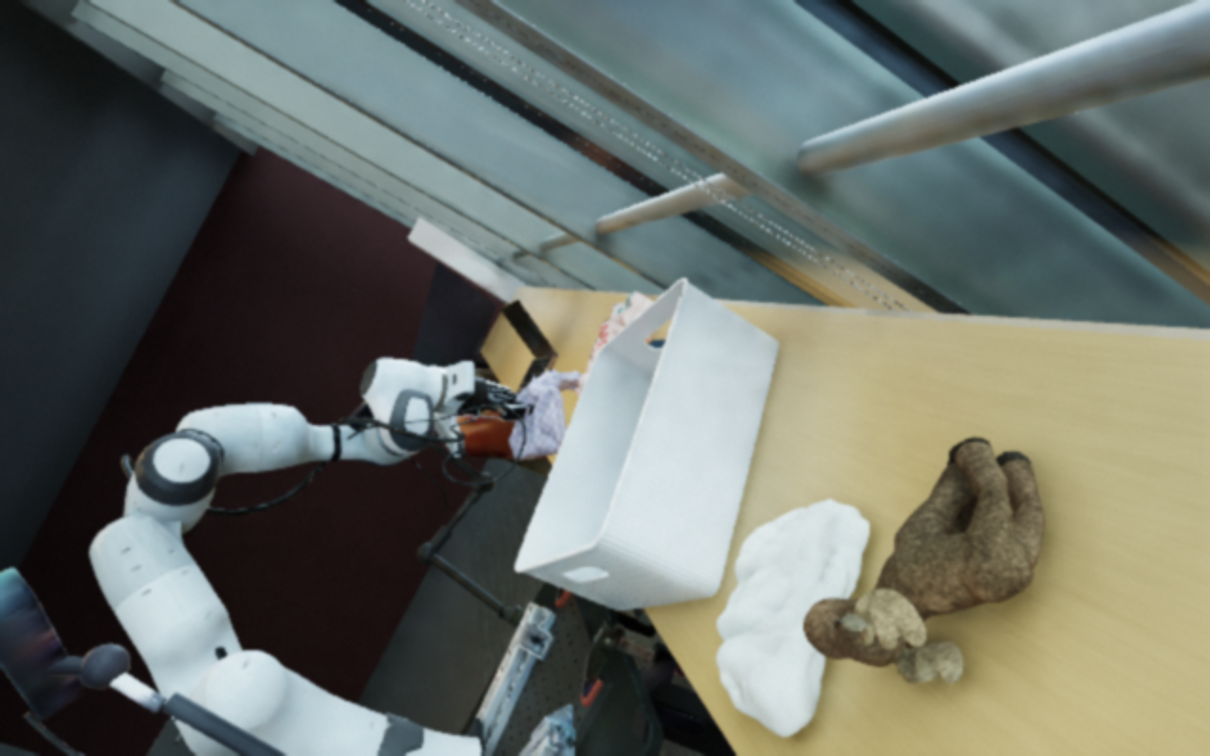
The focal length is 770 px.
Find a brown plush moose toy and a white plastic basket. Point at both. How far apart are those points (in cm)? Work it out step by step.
Brown plush moose toy: at (965, 535), depth ≈ 51.6 cm
White plastic basket: at (674, 445), depth ≈ 89.6 cm
Offset across the image ≈ 16.5 cm
Depth offset = 89.6 − 51.6 = 38.0 cm
Straight-line distance = √(offset across the image² + depth offset²) = √(16.5² + 38.0²) = 41.4 cm
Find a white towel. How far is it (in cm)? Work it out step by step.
Pixel: (779, 588)
Edges: (749, 715), (818, 502)
Size in the image = √((818 − 749)² + (715 − 502)²) = 224 px
Physical size ≈ 19.9 cm
Distance from the camera = focal length × physical size ÷ size in the image = 770 × 19.9 ÷ 224 = 68.4 cm
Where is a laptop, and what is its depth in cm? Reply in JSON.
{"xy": [522, 326], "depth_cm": 249.8}
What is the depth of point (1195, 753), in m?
0.38
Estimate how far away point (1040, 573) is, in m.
0.51
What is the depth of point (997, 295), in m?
0.84
